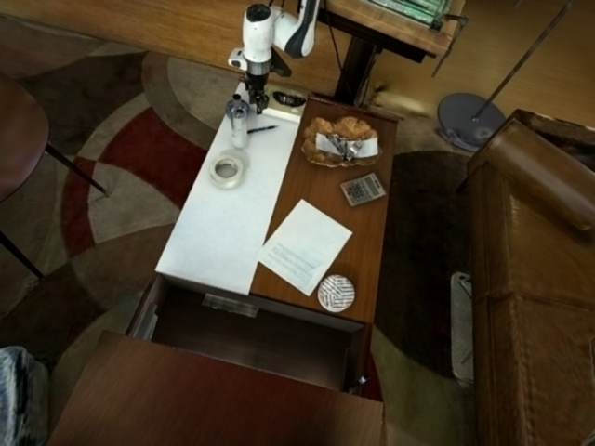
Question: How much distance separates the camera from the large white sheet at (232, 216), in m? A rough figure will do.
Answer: 1.1 meters

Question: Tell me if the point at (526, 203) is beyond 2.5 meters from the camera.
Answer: no

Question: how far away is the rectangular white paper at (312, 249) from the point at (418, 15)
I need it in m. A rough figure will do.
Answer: 0.9 meters

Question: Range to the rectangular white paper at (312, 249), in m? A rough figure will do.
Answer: 1.1 meters

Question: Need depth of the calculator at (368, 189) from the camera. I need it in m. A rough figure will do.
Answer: 1.2 meters

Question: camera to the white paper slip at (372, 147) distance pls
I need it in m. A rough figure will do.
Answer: 1.3 meters

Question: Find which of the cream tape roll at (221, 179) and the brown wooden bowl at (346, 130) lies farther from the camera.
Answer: the brown wooden bowl

